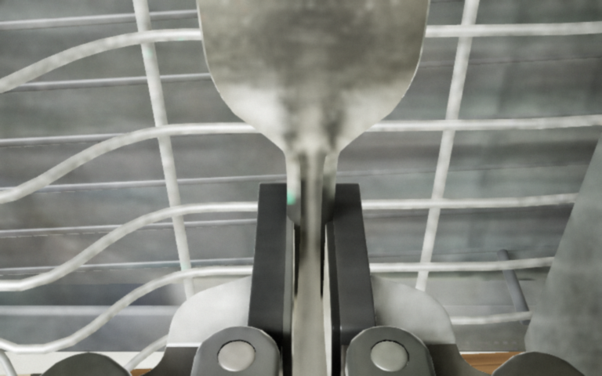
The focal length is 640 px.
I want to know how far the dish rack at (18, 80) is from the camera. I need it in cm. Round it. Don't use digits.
Fifteen centimetres.

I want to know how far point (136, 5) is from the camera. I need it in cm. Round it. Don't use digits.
Seventeen centimetres.

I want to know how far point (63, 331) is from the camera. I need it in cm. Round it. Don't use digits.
Thirty-one centimetres.

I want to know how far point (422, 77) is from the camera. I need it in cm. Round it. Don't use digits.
Twenty-three centimetres.

